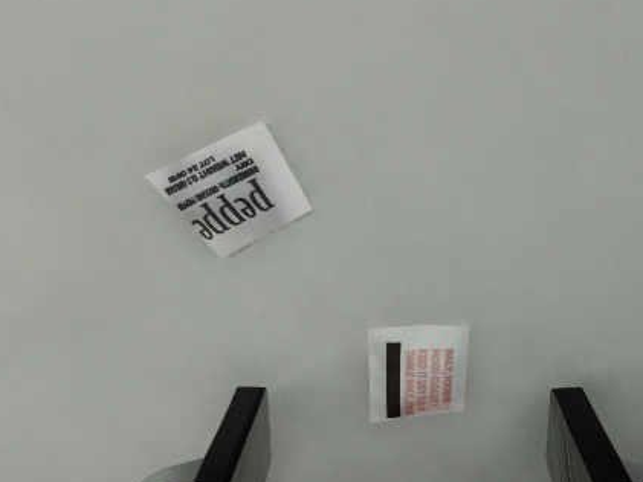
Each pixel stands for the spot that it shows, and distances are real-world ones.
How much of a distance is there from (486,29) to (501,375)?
0.289 ft

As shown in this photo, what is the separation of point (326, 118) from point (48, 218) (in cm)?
7.0

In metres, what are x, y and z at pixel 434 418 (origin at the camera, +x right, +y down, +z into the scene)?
(0.032, 0.048, 0.172)

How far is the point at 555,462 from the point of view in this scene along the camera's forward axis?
0.141 m

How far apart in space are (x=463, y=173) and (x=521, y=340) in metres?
0.048

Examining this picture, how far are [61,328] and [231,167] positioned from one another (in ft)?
0.211

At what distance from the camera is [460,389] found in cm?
16.6

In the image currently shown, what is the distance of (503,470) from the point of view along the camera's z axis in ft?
0.580

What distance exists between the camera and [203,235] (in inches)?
6.12

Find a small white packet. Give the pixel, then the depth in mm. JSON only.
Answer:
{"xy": [258, 202], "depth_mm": 150}

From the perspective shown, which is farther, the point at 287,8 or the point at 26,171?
the point at 26,171

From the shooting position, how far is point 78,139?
152 millimetres

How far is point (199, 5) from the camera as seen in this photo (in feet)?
0.452

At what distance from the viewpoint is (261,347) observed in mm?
168

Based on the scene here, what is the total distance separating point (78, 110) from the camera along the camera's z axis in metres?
0.149

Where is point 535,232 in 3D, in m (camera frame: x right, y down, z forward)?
(0.052, -0.002, 0.149)
